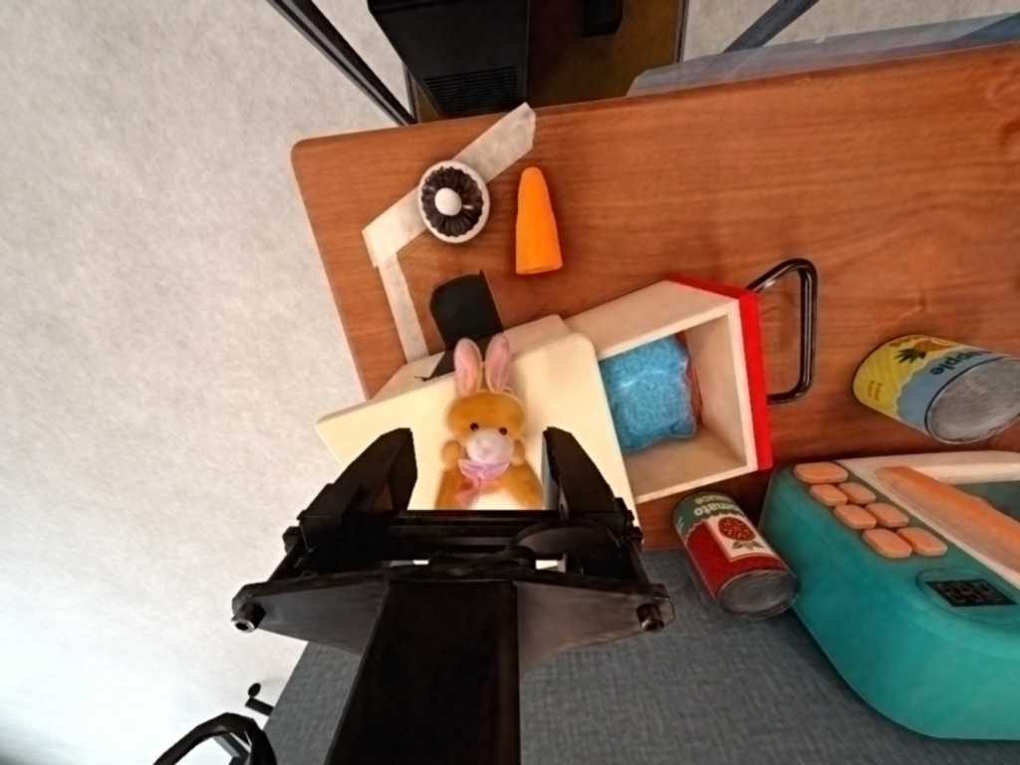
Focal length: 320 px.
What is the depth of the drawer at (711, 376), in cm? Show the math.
Actual size ≈ 12.9 cm
Edges: (684, 277), (738, 475)
Size in the image = √((738 - 684)² + (475 - 277)²) = 205 px
Distance from the camera = focal length · actual size / size in the image = 320 · 12.9 / 205 = 20.1 cm
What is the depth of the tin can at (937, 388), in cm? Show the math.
Actual size ≈ 6.7 cm
Edges: (927, 434), (949, 341)
Size in the image = √((949 - 927)² + (434 - 341)²) = 96 px
Distance from the camera = focal length · actual size / size in the image = 320 · 6.7 / 96 = 22.3 cm
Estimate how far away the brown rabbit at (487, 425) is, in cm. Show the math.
Actual size ≈ 6.6 cm
Edges: (487, 347), (487, 497)
Size in the image = 497 - 347 = 150 px
Distance from the camera = focal length · actual size / size in the image = 320 · 6.6 / 150 = 14.1 cm
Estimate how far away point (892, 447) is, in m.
0.289
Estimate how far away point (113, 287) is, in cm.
89.9
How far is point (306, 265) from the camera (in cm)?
86.2
